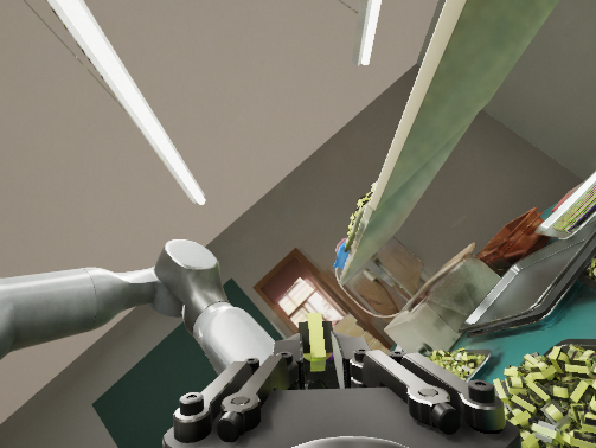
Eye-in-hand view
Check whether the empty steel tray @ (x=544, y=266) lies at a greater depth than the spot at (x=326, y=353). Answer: Yes.
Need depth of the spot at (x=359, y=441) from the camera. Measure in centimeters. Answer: 8.3
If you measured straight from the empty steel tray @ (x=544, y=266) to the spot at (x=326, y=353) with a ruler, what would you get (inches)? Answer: 38.1
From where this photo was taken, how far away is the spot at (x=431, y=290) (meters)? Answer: 1.226
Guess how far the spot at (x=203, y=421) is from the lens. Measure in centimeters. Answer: 10.7
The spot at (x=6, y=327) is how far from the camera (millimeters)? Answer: 439
